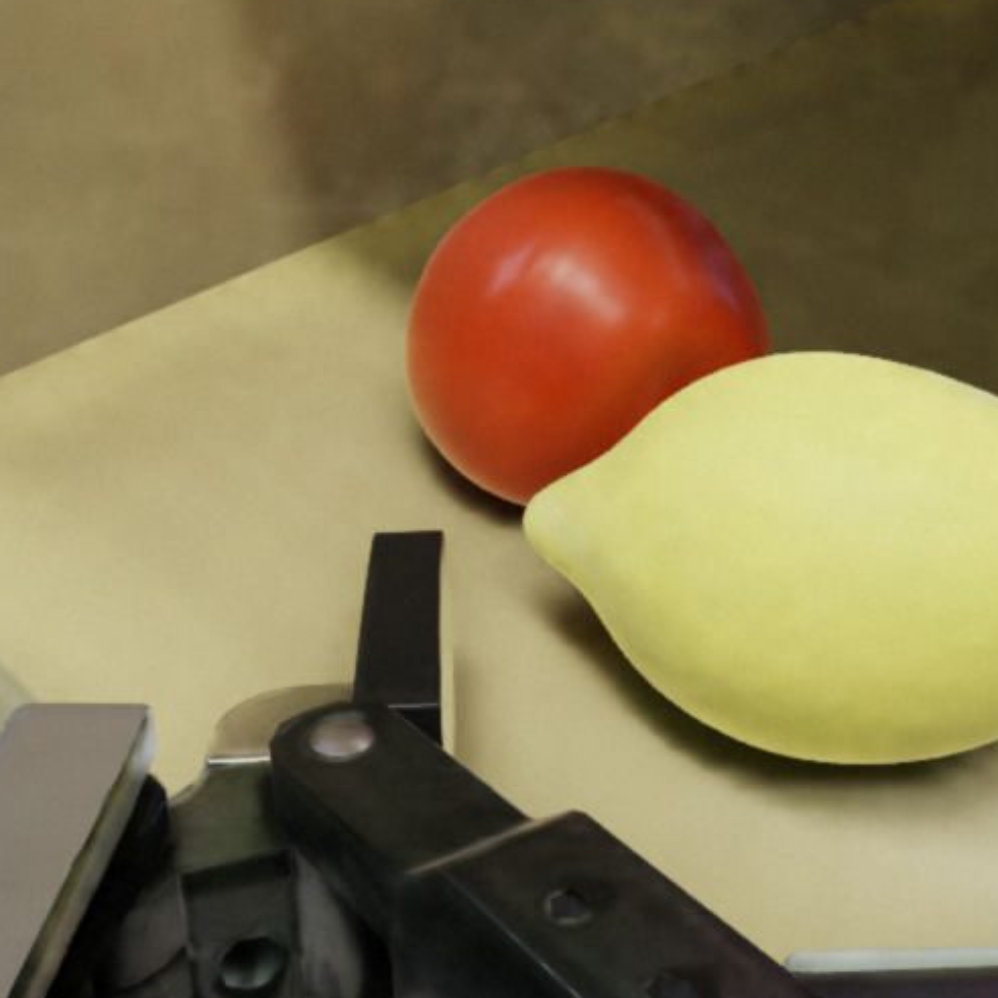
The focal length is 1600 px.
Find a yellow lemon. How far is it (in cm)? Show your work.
Location: (883, 598)
Edges: (723, 369), (992, 741)
Apparent size = √((992 − 723)² + (741 − 369)²) = 459 px
True size ≈ 4.2 cm
Distance from the camera = focal length × true size / apparent size = 1600 × 4.2 / 459 = 14.6 cm
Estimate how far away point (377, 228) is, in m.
0.252
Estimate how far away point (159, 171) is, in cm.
21.7
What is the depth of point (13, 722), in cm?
11.2
